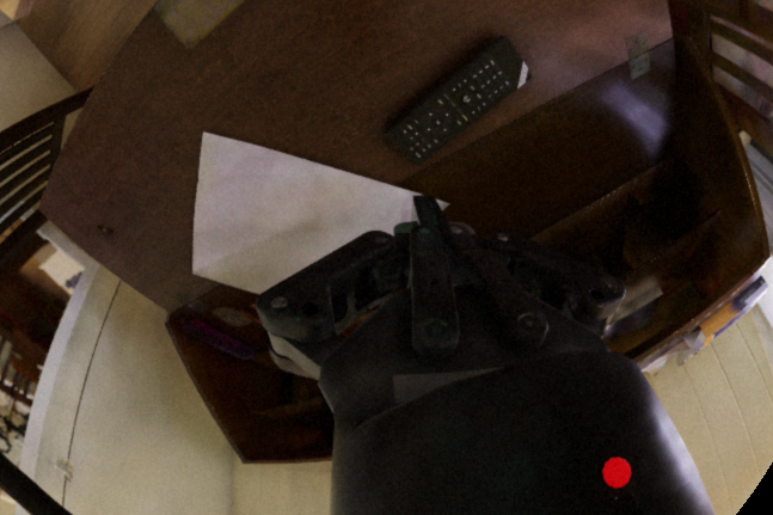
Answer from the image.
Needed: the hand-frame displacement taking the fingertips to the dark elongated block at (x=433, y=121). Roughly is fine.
Right 0.04m / up 0.02m / forward 0.17m.
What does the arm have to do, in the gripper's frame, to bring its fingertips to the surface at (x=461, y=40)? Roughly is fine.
Right 0.06m / up 0.11m / forward 0.17m.
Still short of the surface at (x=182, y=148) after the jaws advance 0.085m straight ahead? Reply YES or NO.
YES.
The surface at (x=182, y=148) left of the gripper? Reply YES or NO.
YES.
